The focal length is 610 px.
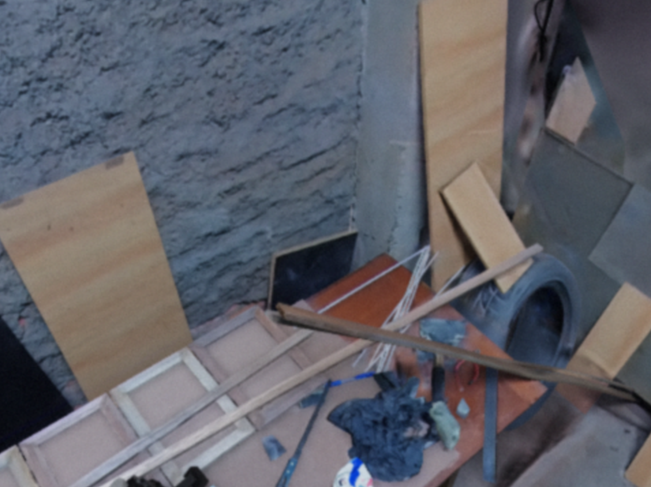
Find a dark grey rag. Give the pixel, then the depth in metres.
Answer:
(396, 420), 1.399 metres

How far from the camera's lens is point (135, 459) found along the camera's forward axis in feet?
4.47

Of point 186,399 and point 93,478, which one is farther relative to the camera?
point 186,399

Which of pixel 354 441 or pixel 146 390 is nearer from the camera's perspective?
pixel 354 441

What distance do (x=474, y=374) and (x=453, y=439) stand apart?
0.23 metres

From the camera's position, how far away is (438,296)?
169.9cm

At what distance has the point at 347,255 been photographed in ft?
7.28

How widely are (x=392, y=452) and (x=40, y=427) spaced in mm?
953

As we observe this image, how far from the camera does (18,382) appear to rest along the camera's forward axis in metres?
1.57

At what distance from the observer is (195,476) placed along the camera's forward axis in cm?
120.8

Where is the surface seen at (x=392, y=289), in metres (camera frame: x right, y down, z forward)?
(0.193, 0.134, 1.755)

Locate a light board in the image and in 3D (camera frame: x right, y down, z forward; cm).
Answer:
(489, 243), at (49.6, 0.1, 183.5)

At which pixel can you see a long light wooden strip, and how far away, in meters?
[146,468], 1.333 meters

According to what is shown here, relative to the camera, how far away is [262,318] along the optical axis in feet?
5.38

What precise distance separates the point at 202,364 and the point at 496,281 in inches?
35.23

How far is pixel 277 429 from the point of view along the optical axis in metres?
1.43

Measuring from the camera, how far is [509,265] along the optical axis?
179.4cm

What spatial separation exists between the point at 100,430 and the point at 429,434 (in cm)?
75.2

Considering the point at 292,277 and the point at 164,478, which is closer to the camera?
the point at 164,478

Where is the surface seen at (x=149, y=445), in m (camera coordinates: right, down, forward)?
(-0.388, 0.448, 1.379)
